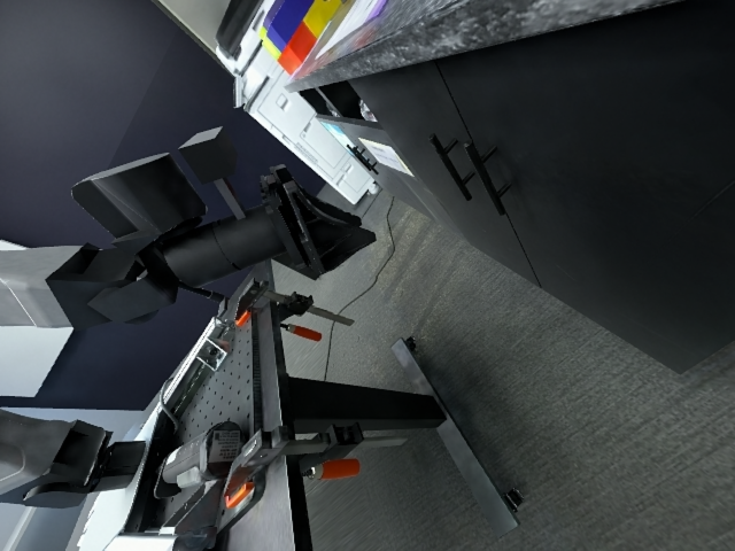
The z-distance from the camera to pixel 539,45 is 17.7cm.
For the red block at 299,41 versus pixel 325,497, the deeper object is pixel 325,497.
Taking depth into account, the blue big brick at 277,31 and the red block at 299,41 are 7.2cm apart.
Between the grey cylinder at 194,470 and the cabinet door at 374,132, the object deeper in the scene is the cabinet door.
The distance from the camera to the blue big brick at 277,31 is 77.2cm.
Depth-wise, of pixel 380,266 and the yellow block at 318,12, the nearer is the yellow block at 318,12.
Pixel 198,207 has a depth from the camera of 21.5cm.
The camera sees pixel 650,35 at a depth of 13.2cm.
